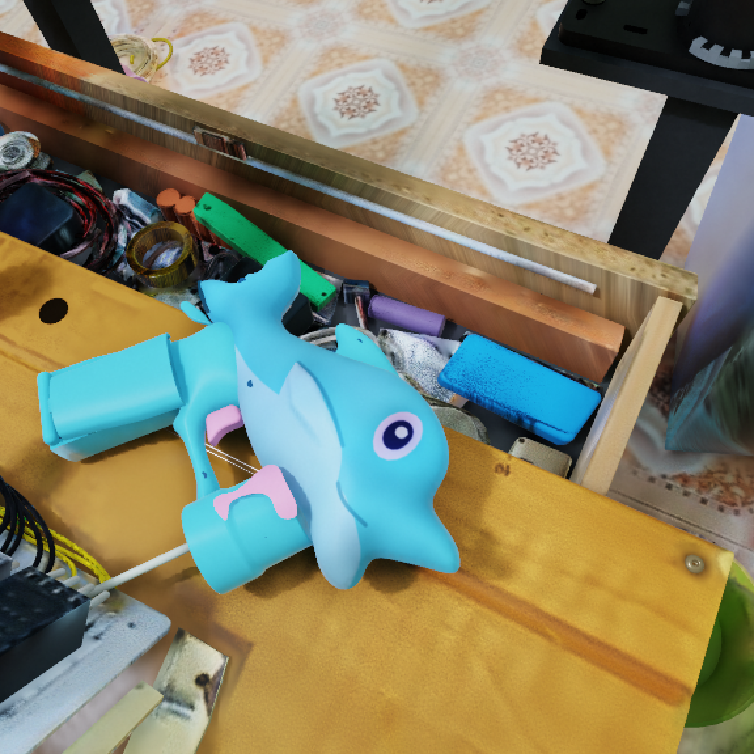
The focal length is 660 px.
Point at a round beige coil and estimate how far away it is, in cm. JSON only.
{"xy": [132, 39], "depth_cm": 163.2}
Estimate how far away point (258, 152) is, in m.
0.490
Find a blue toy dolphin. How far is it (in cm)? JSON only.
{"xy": [352, 445], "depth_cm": 27.2}
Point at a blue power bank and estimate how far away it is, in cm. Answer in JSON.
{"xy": [503, 386], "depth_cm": 45.2}
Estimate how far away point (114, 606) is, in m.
0.289
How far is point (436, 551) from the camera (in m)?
0.261
